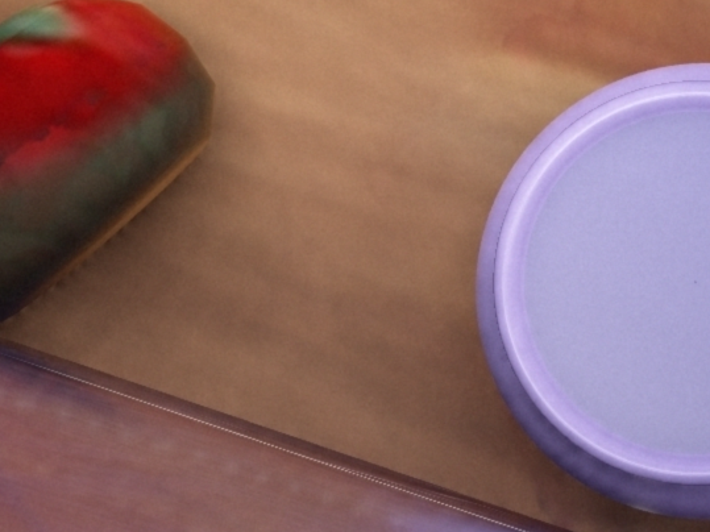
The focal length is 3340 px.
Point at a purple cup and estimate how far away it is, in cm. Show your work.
Position in the image: (642, 266)
Edges: (682, 64), (682, 517)
Apparent size = 517 - 64 = 453 px
Physical size ~ 4.6 cm
Distance = focal length * physical size / apparent size = 3340 * 4.6 / 453 = 33.9 cm
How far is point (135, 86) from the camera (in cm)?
36.2
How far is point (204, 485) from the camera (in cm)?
23.0
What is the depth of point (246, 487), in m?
0.24
